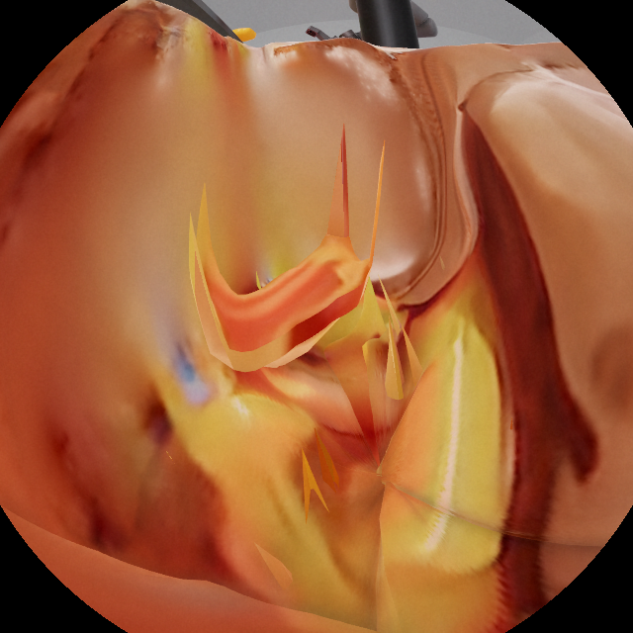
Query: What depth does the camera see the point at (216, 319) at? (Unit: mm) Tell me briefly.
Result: About 92 millimeters.
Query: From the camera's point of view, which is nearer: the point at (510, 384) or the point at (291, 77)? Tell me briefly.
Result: Going with the point at (510, 384).
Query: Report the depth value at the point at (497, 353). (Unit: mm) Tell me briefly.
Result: Looks like 74 millimeters.
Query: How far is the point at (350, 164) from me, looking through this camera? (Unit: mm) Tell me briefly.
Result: Estimated at 202 millimeters.
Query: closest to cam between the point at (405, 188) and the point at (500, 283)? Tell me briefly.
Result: The point at (500, 283) is the nearer one.
